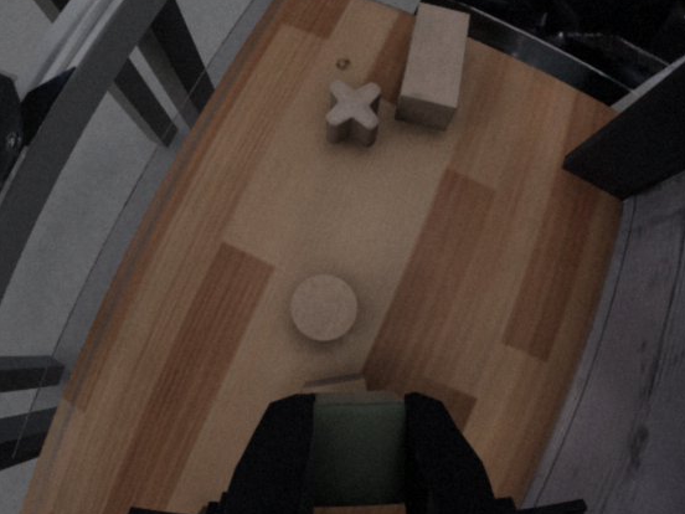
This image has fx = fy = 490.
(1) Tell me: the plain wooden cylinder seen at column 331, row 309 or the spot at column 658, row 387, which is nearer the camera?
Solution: the spot at column 658, row 387
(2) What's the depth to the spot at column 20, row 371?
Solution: 607 mm
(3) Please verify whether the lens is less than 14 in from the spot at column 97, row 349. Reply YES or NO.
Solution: YES
